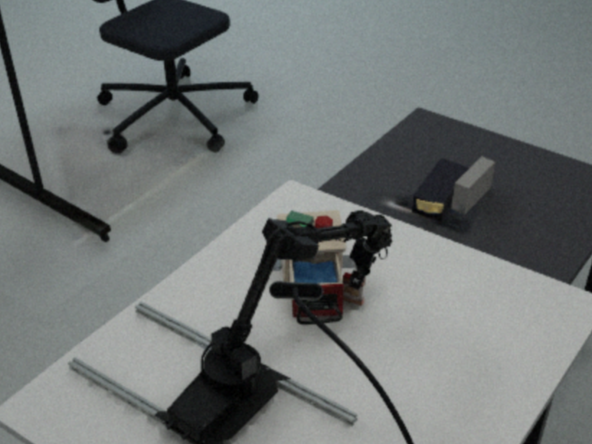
distance from the point at x=369, y=287 to the point at x=421, y=242 (m): 0.22
sensor-to-point at x=329, y=257 distance (m): 1.90
viewer distance to the point at x=369, y=287 (m): 1.93
